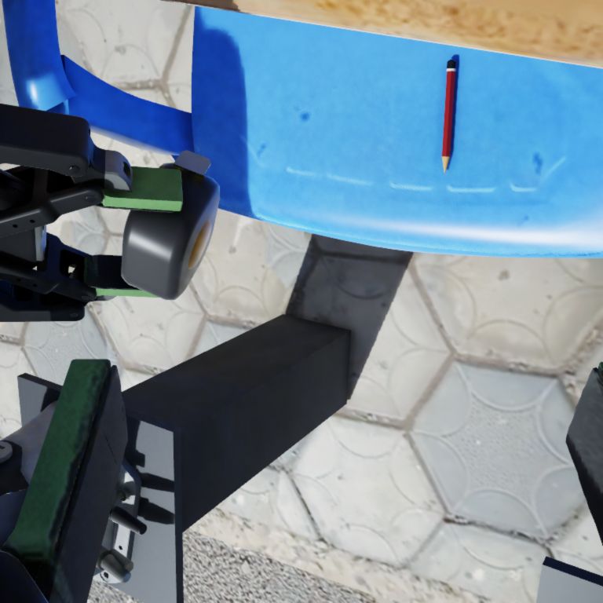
Could you estimate how far the red pencil located at (448,121) is from the camera?
a) 12.1 in
b) 44.3 in
c) 23.1 in
=> c) 23.1 in
Which sits further from the lens, the point at (8,519) or the point at (402,244)?
a) the point at (402,244)
b) the point at (8,519)
=> a) the point at (402,244)
I need the depth offset of the point at (322,354) relative to the point at (269,80), please.
a) 25.8 in
b) 16.9 in
=> b) 16.9 in
